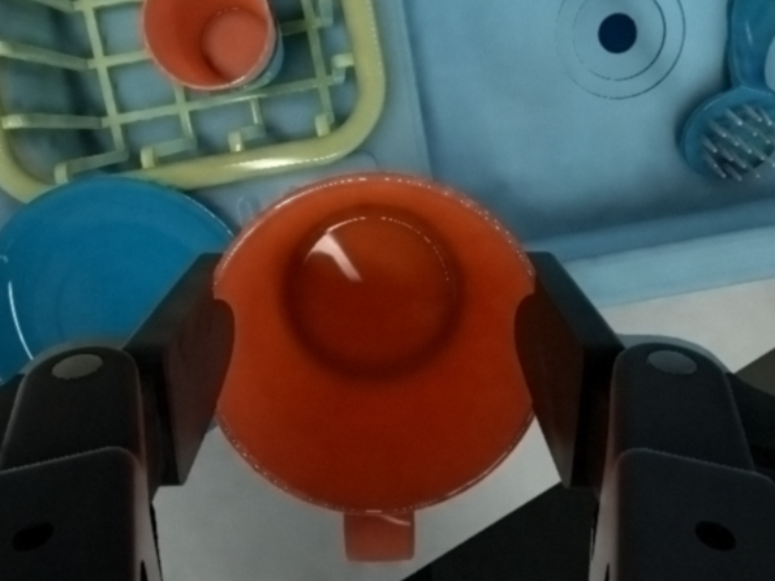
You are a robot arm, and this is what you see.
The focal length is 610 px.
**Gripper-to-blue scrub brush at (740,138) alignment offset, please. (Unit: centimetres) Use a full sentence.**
In the plane normal to the approach direction, the tool must move to align with the blue scrub brush at (740,138) by 15.7 cm to the right and 0.4 cm up.

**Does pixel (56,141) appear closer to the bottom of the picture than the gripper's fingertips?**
No.

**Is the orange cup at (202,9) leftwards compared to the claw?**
Yes

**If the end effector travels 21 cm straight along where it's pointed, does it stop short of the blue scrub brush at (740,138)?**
No

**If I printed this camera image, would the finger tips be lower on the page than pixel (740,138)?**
Yes.

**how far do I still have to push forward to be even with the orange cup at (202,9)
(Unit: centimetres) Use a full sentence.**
To be level with the orange cup at (202,9), the gripper must still advance 13.4 cm.

